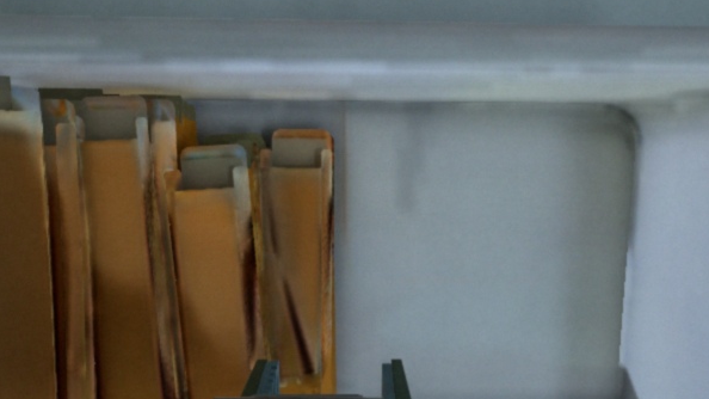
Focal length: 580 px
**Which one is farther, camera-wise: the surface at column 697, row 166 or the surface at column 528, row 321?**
surface at column 528, row 321

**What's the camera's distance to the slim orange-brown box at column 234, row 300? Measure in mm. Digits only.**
227

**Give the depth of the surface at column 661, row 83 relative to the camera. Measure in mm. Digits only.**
192

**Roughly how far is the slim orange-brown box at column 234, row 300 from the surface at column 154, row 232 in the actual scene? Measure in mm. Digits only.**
40

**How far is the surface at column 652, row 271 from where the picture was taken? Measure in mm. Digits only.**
253

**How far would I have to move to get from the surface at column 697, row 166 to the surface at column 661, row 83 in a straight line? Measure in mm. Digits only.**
52

